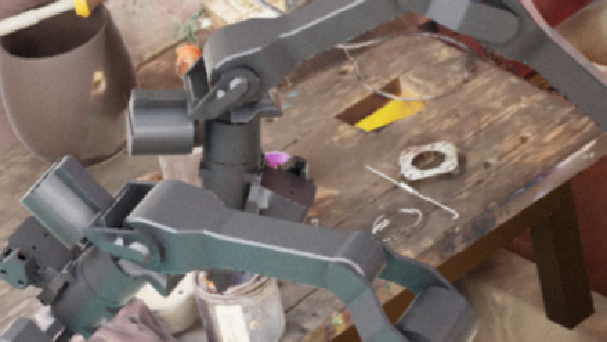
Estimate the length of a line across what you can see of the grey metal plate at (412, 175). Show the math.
True span ≈ 6.4 cm
Opposite edges: (398, 165), (457, 156)
Span in pixels = √((457 − 398)² + (165 − 156)²) = 60 px
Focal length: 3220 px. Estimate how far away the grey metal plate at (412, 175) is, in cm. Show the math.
Distance from the camera = focal length × true span ÷ span in pixels = 3220 × 6.4 ÷ 60 = 343.5 cm
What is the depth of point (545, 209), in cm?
356.3
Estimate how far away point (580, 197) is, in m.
3.853
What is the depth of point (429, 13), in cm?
305.6
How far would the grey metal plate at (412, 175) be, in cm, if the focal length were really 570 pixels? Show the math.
Distance from the camera = focal length × true span ÷ span in pixels = 570 × 6.4 ÷ 60 = 60.8 cm
